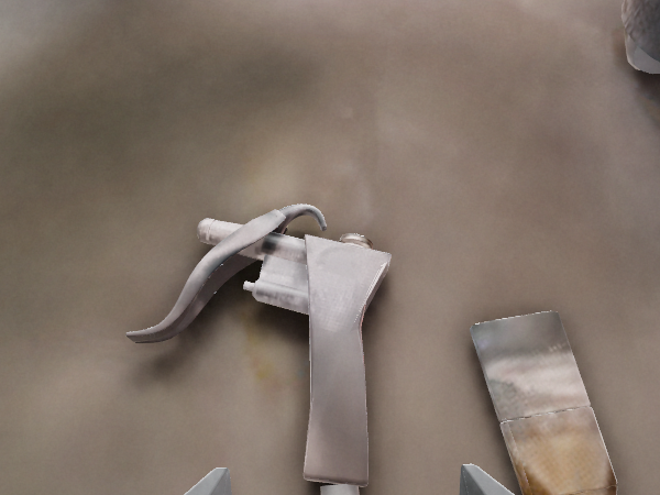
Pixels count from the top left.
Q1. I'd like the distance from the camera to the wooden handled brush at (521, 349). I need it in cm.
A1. 19.7 cm.

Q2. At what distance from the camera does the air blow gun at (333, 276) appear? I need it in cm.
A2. 20.6 cm.

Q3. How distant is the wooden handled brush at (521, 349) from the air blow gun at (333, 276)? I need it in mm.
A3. 82 mm.

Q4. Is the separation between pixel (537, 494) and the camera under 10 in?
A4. Yep.

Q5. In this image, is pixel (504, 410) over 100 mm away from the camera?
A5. Yep.

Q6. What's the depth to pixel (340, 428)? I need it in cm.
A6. 17.8 cm.

